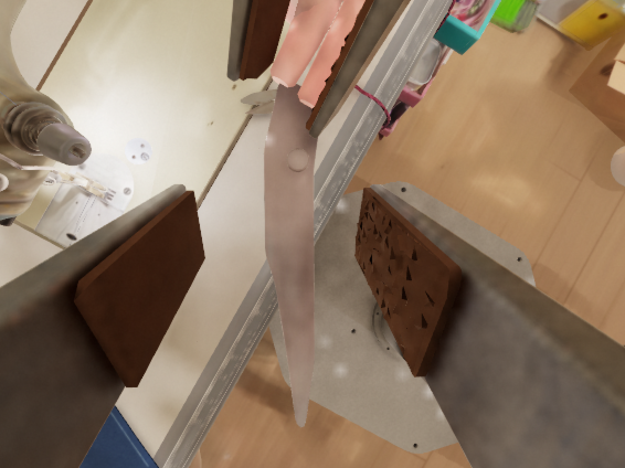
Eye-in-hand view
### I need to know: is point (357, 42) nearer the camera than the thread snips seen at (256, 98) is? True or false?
True

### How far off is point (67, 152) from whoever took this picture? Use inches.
4.6 inches

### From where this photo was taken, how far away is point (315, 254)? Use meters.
0.614 meters

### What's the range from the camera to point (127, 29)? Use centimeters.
23.3 centimeters

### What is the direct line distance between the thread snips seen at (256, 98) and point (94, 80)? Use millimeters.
152 millimeters

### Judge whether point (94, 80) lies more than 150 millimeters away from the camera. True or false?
True

